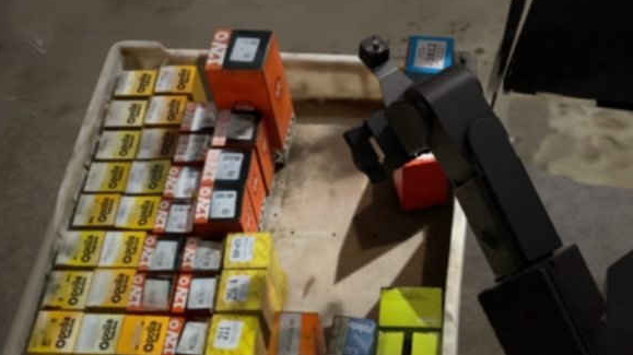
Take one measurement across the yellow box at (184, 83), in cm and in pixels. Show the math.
True size ≈ 6.6 cm
Edge pixels: (156, 83), (201, 83)
Size in the image = 201 - 156 = 45 px
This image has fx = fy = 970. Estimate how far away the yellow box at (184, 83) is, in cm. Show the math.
Distance from the camera = focal length * true size / size in the image = 970 * 6.6 / 45 = 142.3 cm
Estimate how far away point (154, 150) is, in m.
1.307
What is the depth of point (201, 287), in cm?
117.2
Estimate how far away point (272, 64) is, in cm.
128.7
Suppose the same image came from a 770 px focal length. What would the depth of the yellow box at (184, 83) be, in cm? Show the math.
Distance from the camera = focal length * true size / size in the image = 770 * 6.6 / 45 = 112.9 cm
